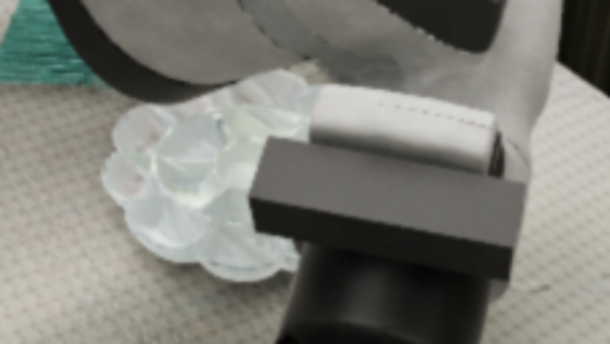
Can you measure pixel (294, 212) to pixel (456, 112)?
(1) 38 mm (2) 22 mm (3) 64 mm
3
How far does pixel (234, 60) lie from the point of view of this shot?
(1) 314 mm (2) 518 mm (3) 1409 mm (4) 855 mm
2
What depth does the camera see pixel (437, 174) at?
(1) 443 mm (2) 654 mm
1
